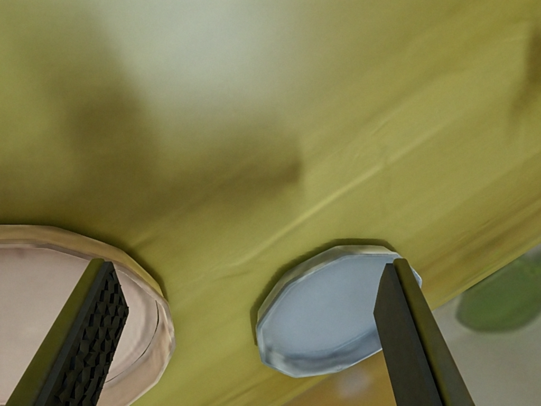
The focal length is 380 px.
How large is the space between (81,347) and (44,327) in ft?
0.383

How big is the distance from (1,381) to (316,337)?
0.601ft

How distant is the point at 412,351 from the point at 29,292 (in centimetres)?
16.7

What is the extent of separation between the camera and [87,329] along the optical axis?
98 mm

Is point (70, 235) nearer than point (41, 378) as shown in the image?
No

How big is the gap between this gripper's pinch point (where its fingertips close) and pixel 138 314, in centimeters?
10.8

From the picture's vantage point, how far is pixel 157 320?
0.692 feet

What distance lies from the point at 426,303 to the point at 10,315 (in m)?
0.182

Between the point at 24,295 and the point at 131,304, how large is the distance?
0.156 ft

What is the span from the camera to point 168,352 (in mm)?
202

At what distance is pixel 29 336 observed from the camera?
189mm

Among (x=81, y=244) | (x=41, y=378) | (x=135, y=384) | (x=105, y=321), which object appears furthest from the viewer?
(x=135, y=384)

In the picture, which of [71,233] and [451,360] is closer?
[451,360]

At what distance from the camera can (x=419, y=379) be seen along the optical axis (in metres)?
0.088

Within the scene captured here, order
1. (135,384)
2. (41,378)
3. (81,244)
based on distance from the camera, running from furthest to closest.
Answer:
(135,384), (81,244), (41,378)

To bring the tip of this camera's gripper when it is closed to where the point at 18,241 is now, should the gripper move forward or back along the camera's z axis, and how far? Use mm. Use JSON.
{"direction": "forward", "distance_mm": 21}

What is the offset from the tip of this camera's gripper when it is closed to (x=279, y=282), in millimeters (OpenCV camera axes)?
(12, 18, 95)

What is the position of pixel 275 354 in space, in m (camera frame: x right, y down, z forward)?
(0.003, 0.100, 0.252)

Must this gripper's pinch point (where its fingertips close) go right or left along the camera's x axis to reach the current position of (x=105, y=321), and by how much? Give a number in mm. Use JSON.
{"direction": "left", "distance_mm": 40}

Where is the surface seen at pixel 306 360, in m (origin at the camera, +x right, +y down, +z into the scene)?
(0.025, 0.110, 0.268)

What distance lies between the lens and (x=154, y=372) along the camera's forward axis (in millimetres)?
213

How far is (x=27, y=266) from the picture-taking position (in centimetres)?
16.8

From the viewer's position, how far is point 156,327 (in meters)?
0.214

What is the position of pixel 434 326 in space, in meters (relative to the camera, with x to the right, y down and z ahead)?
(0.041, 0.031, 0.095)

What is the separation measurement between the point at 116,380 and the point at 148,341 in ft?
0.116

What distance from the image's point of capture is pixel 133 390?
217mm
